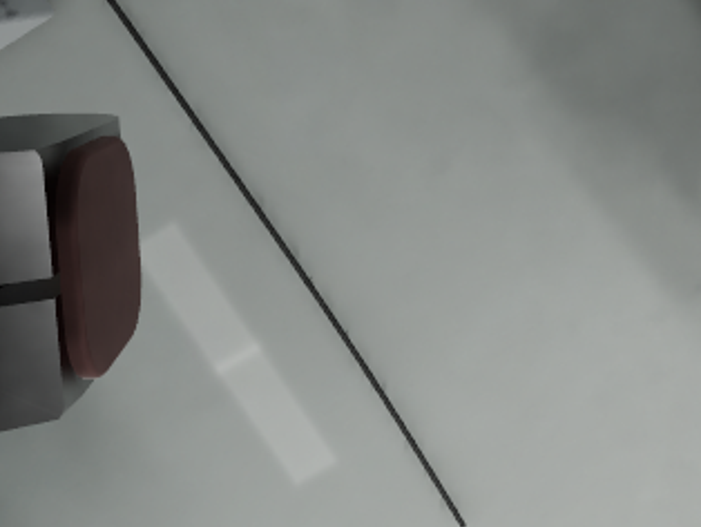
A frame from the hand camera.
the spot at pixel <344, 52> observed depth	105.1 centimeters
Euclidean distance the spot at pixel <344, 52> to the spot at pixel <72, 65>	29.4 centimeters
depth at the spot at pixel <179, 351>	115.4 centimeters
